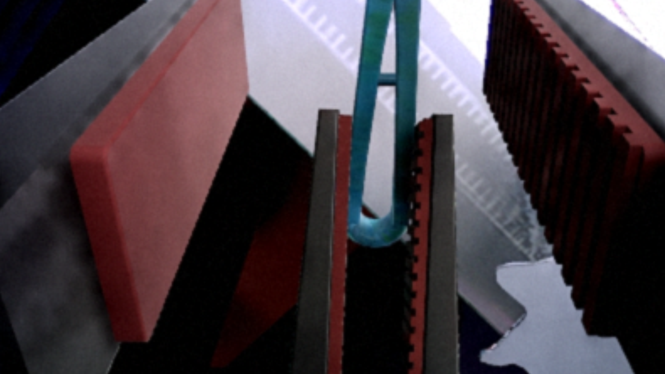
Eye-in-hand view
From the lens, the spot at pixel (x=111, y=351) is about 6 centimetres away.
From the lens, the spot at pixel (x=174, y=118) is about 8 centimetres away.
From the lens, the spot at pixel (x=606, y=331) is about 6 centimetres away.
From the lens, the spot at pixel (x=256, y=206) is about 99 centimetres away.
From the lens, the spot at pixel (x=212, y=113) is about 10 centimetres away.
